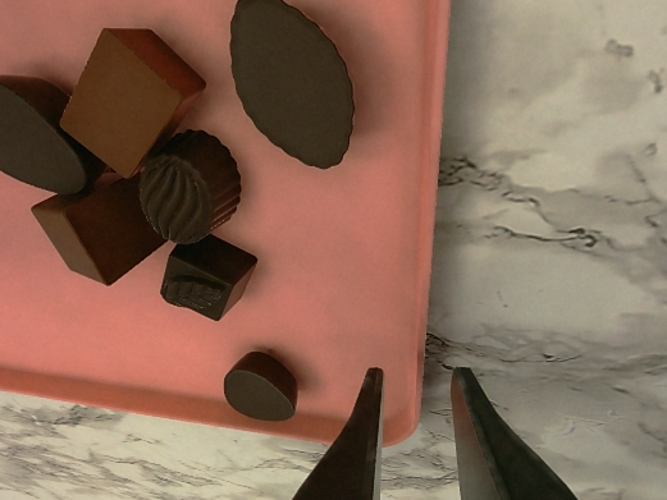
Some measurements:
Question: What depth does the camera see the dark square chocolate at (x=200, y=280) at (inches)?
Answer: Approx. 5.4 in

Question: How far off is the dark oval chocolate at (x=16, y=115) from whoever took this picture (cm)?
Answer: Approx. 11.8 cm

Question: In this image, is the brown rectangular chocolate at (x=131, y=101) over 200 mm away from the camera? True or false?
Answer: False

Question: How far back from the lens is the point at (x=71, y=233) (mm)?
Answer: Approx. 123 mm

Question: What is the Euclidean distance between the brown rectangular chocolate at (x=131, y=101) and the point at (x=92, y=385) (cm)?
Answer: Approx. 18.9 cm

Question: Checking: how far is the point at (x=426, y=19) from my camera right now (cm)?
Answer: Approx. 8.3 cm

